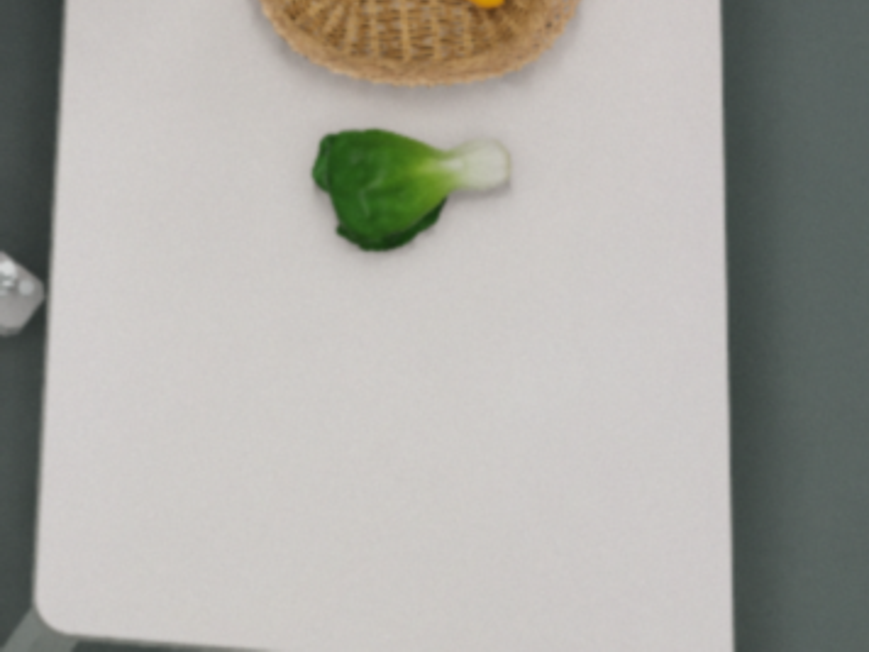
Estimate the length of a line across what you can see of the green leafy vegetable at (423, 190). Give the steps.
Physical span ≈ 15.2 cm
Endpoints: (320, 190), (487, 190)
Span in the image = 487 - 320 = 167 px
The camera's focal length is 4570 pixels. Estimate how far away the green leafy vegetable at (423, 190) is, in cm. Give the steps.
Depth = focal length × physical span / span in the image = 4570 × 15.2 / 167 = 416.0 cm
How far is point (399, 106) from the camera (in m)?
4.119
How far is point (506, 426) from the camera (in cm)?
406.1
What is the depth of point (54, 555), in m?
3.914
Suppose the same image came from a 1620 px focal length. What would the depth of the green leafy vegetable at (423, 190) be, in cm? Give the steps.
Depth = focal length × physical span / span in the image = 1620 × 15.2 / 167 = 147.4 cm
